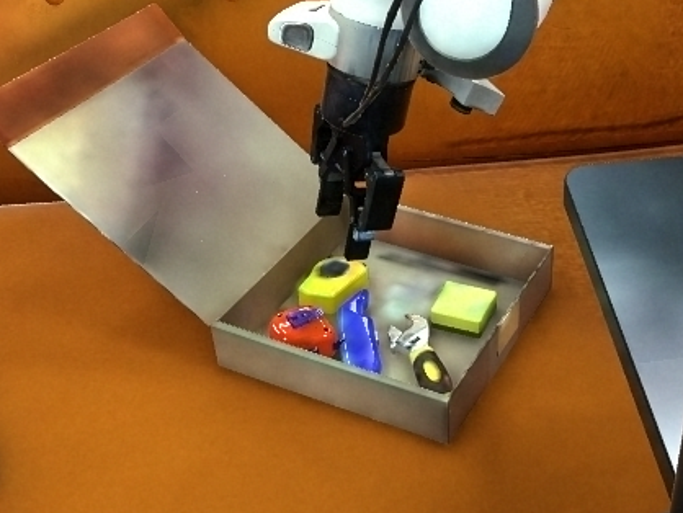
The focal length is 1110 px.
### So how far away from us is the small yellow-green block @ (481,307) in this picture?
Maybe 107.0 centimetres.

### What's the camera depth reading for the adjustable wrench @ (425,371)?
Estimated at 101.0 centimetres.

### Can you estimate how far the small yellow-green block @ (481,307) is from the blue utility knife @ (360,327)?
Estimated: 11.8 centimetres.

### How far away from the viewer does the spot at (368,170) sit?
Its depth is about 93.0 centimetres.

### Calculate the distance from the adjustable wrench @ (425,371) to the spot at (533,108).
roughly 43.0 centimetres

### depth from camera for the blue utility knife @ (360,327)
Depth: 106.5 centimetres.

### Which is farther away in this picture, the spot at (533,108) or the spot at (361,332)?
It's the spot at (533,108).

